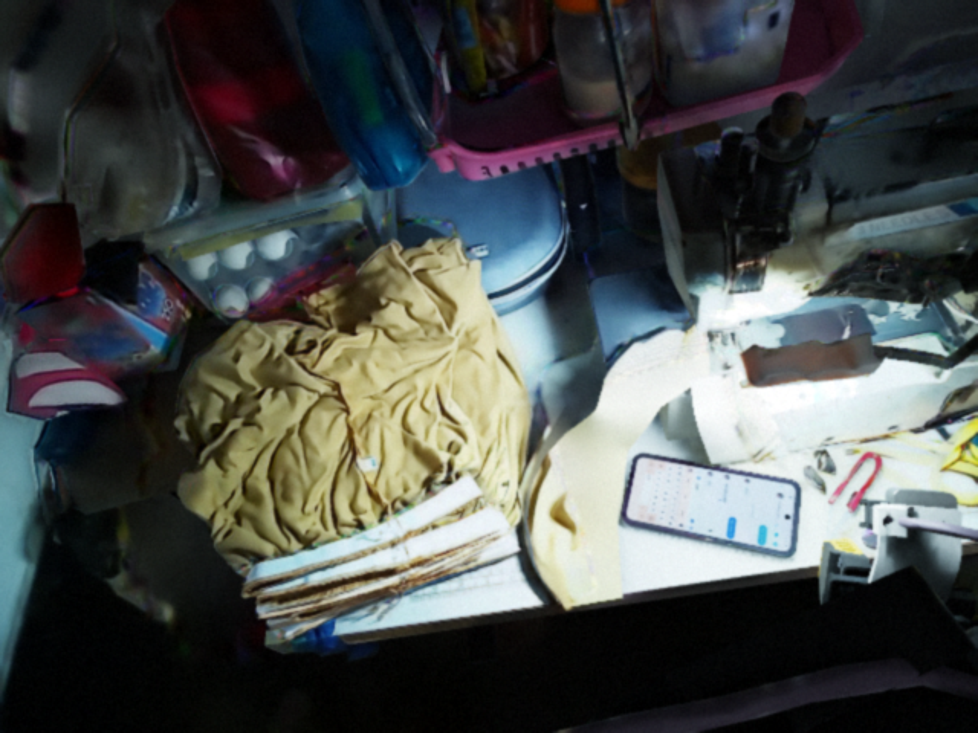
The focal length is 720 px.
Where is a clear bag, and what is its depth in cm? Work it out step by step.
Pixel: (129, 84)
Endpoints: (100, 39), (151, 228)
Apparent size = √((151 − 100)² + (228 − 39)²) = 196 px
True size ≈ 19.2 cm
Depth = focal length × true size ÷ apparent size = 720 × 19.2 ÷ 196 = 70.5 cm
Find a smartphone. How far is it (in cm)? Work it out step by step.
Pixel: (689, 503)
Endpoints: (626, 485), (799, 522)
Apparent size = √((799 − 626)² + (522 − 485)²) = 177 px
True size ≈ 16.3 cm
Depth = focal length × true size ÷ apparent size = 720 × 16.3 ÷ 177 = 66.3 cm
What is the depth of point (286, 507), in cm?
72.2
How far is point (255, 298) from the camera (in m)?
0.915
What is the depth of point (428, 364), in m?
0.801
